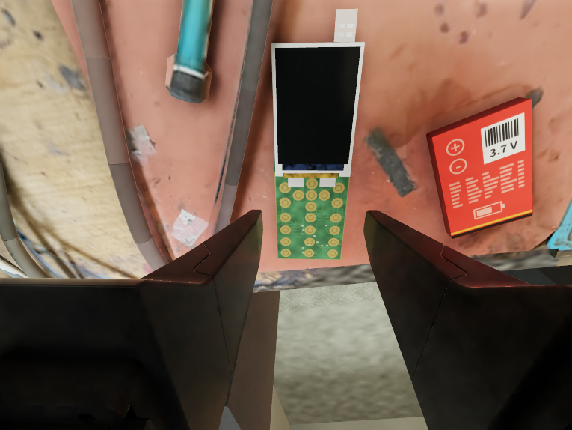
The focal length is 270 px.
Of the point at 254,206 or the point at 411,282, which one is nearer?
the point at 411,282

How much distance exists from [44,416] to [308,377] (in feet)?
5.911

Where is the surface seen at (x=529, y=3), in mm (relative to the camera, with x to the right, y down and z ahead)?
(80, -69, 89)

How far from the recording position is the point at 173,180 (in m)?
0.124

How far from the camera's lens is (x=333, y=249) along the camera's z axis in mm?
137

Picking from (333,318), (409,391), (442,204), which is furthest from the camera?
(409,391)

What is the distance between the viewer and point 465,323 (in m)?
0.053

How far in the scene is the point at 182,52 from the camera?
8.9 centimetres

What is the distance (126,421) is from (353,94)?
107 mm

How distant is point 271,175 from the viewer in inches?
4.78

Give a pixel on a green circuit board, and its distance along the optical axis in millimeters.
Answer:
(297, 220), 130 millimeters

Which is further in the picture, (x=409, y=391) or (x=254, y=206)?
(x=409, y=391)

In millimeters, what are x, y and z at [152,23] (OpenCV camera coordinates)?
(-47, -67, 95)

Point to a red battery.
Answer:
(491, 177)

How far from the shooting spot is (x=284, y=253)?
0.459 ft

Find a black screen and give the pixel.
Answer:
(307, 82)

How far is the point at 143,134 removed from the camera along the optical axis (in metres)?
0.114

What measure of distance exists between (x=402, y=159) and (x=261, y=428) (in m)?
0.333

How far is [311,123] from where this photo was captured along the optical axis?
0.105 meters
